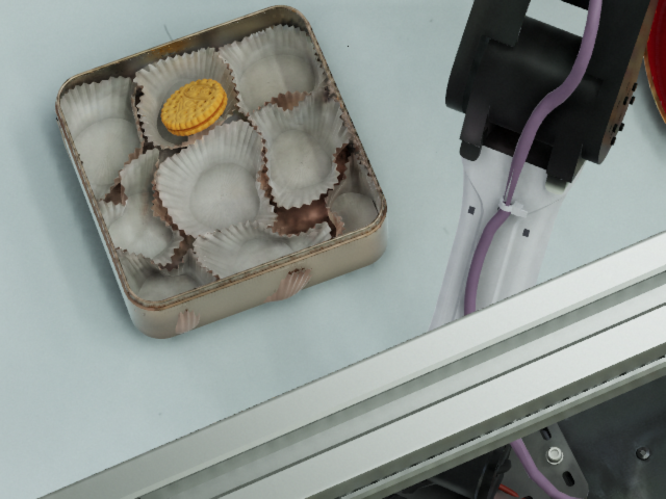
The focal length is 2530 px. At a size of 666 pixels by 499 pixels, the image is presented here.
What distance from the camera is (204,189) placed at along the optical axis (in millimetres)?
1763

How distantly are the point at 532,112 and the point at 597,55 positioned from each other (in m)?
0.047

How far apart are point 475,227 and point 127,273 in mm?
364

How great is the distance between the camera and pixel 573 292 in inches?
26.79

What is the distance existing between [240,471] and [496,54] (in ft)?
2.377

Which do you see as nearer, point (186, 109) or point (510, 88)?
point (510, 88)

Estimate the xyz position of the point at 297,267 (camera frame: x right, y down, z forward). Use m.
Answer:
(-0.024, 0.012, 1.692)

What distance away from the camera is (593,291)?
680 millimetres

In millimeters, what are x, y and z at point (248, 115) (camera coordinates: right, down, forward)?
(-59, -93, 1760)

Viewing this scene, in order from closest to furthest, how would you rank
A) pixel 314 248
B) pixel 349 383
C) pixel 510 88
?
pixel 349 383, pixel 510 88, pixel 314 248

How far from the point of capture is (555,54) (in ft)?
4.482

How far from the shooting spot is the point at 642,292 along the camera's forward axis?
2.261 ft

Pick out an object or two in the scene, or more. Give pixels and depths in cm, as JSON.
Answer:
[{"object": "metal cookie box", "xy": [244, 295], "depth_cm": 170.0}, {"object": "white pleated paper baking cup", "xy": [189, 188], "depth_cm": 176.2}, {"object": "orange cookie", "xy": [182, 108], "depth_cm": 175.9}]

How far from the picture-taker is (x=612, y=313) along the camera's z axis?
0.687 metres

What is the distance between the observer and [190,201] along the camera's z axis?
1759 millimetres

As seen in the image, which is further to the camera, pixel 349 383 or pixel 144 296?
pixel 144 296

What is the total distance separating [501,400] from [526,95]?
28.01 inches

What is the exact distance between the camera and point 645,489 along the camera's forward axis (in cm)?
166.5
